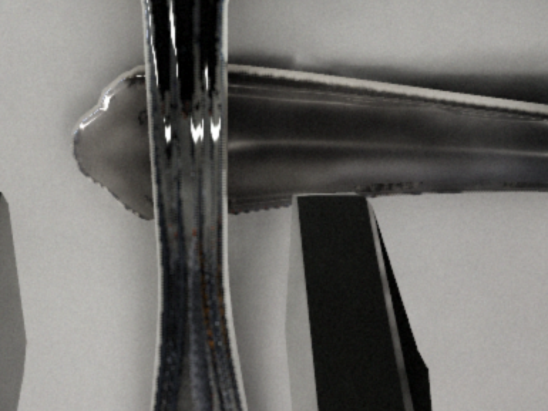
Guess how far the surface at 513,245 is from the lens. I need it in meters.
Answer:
Depth: 0.16 m.
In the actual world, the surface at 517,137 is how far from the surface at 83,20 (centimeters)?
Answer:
approx 5 cm
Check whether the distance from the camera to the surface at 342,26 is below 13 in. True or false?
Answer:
true
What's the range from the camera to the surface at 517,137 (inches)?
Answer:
I'd estimate 5 in.
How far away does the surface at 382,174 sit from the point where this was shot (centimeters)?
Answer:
About 14 cm.
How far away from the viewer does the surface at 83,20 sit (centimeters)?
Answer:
Approximately 13 cm.
